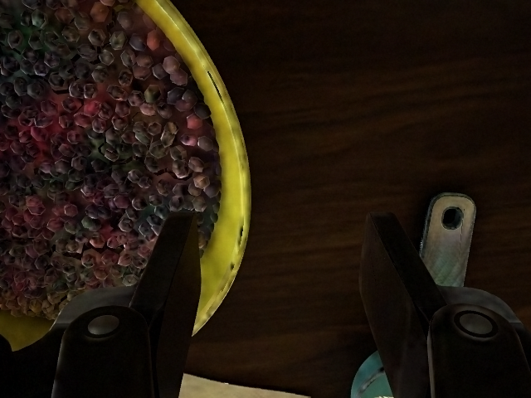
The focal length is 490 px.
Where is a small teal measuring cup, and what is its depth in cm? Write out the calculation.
Pixel: (448, 254)
Edges: (422, 234), (470, 242)
Size in pixels = √((470 − 422)² + (242 − 234)²) = 49 px
Actual size ≈ 2.2 cm
Distance from the camera = focal length × actual size / size in pixels = 490 × 2.2 / 49 = 22.0 cm
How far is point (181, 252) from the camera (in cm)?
9.3
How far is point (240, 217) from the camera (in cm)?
15.9
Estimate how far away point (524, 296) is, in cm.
25.6
